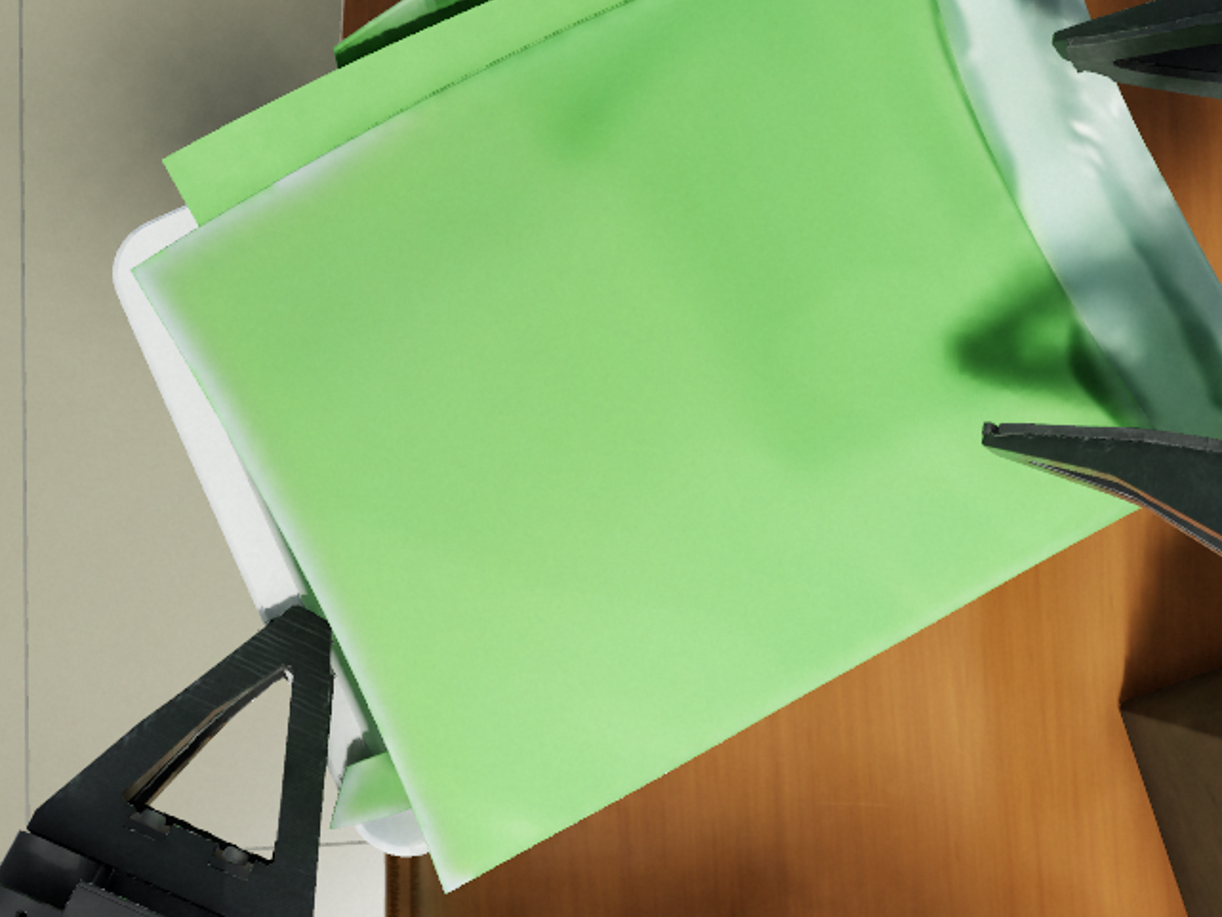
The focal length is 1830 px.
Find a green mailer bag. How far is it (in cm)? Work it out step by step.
Pixel: (578, 427)
Edge pixels: (299, 564), (1141, 138)
Span in pixels = sqrt((1141 - 299)**2 + (564 - 138)**2) = 944 px
Actual span ~ 24.2 cm
Distance from the camera = focal length * actual span / span in pixels = 1830 * 24.2 / 944 = 46.9 cm
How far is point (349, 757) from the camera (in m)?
0.45
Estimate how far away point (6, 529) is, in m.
1.27
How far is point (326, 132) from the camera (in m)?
0.42
